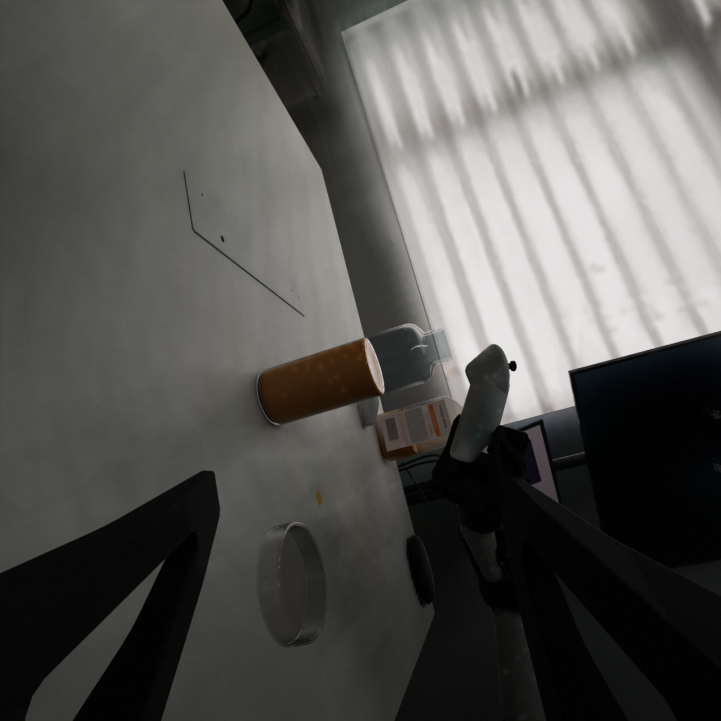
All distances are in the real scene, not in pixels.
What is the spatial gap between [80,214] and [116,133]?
119 mm

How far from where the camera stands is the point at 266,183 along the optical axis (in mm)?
768

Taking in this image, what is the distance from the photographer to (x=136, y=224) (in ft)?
1.243

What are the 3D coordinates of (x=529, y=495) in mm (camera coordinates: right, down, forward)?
(36, 29, 98)

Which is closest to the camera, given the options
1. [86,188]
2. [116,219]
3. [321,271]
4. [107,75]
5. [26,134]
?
[26,134]

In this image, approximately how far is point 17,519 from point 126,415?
9.5cm

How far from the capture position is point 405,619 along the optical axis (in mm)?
780

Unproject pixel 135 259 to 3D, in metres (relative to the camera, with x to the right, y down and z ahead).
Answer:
(-0.180, -0.081, 0.363)

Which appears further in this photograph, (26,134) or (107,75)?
(107,75)

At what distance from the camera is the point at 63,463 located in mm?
248

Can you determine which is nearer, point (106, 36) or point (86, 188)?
point (86, 188)

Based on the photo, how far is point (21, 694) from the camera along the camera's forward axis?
5.4cm

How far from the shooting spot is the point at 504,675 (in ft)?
1.822

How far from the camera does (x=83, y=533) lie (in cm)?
24.7

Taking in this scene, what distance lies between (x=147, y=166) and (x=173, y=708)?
425mm

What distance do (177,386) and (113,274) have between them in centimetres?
9.6

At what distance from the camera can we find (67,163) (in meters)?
0.322
